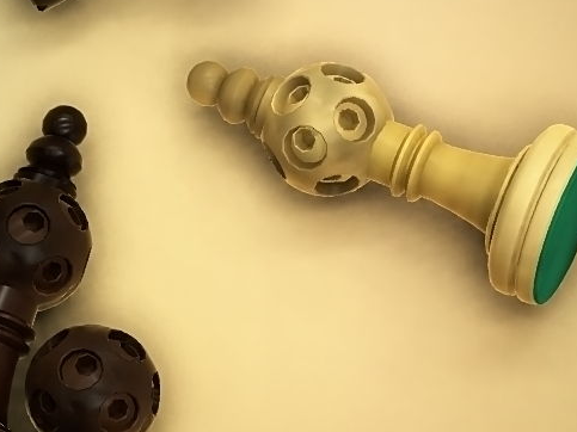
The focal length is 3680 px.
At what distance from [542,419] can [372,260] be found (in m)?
0.039

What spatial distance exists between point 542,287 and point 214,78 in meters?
0.065

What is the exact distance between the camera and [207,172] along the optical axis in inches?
24.10

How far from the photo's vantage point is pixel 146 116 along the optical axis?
0.616 m

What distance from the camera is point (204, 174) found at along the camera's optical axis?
2.008ft

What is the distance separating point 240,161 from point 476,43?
0.145 ft

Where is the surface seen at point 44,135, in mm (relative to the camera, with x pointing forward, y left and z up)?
(605, 40, 13)

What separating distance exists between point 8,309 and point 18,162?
0.113 feet

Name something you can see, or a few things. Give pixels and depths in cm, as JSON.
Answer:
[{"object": "dark pawn", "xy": [42, 264], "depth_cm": 59.0}, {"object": "headless dark chessman", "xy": [77, 413], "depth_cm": 58.0}, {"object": "light pawn", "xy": [553, 189], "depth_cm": 57.8}]

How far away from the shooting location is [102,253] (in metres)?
0.609

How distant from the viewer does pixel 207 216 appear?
0.610 m

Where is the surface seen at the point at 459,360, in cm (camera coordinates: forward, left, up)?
(60.1, -2.8, -2.4)

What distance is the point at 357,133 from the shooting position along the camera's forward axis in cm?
59.5

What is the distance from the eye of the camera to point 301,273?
0.606m

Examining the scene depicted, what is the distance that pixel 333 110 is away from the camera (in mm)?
592
